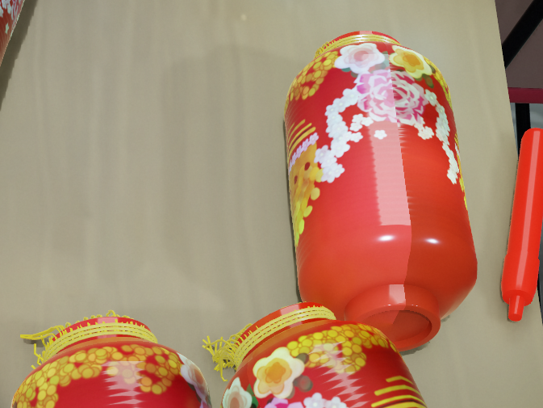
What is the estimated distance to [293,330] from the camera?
794mm

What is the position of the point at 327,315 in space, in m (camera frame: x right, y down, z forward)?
(0.031, 0.062, 0.818)

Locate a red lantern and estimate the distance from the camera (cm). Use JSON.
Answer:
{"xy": [384, 270], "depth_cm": 83.3}

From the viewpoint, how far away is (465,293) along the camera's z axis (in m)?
0.870

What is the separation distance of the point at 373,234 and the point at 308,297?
64mm

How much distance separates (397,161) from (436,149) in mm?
32

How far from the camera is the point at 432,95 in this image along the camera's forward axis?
90.2cm

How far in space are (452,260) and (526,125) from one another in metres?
0.982

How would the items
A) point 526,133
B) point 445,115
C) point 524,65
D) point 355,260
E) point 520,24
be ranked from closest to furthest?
point 355,260, point 445,115, point 526,133, point 520,24, point 524,65

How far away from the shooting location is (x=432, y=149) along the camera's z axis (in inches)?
34.33

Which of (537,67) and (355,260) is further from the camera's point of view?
(537,67)

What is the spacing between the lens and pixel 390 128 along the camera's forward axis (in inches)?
34.31

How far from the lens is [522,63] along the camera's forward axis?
1472 mm

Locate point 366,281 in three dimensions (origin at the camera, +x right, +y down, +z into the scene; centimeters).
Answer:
(5.5, 4.4, 83.7)

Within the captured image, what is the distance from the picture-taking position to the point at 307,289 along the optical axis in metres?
0.862

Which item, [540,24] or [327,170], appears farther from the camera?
[540,24]

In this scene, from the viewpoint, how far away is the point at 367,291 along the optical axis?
2.759 ft

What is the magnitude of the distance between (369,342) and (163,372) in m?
0.114
